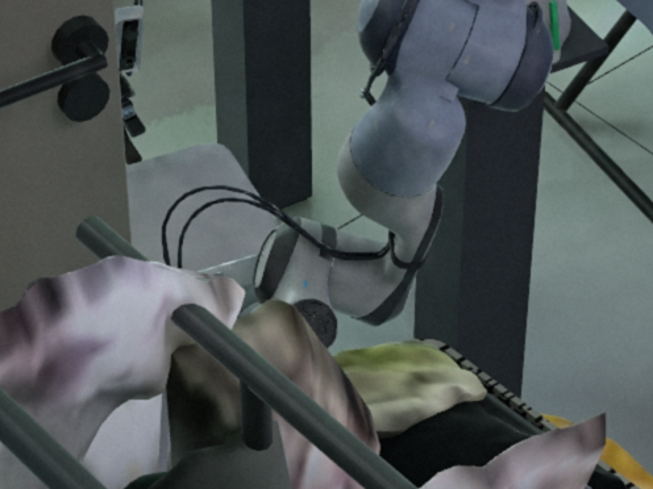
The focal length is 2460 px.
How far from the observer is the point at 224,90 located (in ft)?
12.344

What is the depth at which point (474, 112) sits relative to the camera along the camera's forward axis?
3.006 meters

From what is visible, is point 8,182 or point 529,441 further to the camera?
point 8,182

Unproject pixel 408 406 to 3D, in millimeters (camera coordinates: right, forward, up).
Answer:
(82, 2452, -162)

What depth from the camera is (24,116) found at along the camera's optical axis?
2.681m

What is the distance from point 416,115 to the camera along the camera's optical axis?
2.632 metres

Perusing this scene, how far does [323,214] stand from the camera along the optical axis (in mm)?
3873

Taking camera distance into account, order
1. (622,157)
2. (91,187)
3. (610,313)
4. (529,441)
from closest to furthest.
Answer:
(529,441) → (91,187) → (610,313) → (622,157)

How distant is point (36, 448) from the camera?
144.0cm

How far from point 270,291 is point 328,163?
3.580ft

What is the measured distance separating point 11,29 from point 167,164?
0.750m

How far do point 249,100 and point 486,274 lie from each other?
63.5cm

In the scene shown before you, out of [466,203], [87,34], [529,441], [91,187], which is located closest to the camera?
[529,441]

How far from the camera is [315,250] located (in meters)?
2.891

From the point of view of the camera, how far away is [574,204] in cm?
389.1

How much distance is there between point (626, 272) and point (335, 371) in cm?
191.0

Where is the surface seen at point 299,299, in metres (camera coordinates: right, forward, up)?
(-0.031, 2.849, -0.063)

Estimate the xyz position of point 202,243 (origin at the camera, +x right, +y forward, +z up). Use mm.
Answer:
(-162, 3213, 1)

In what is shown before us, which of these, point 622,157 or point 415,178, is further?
point 622,157

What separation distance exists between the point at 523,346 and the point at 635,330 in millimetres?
389

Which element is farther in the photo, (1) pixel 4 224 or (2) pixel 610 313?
(2) pixel 610 313

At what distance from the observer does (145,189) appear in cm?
329.1

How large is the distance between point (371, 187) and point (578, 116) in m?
1.405
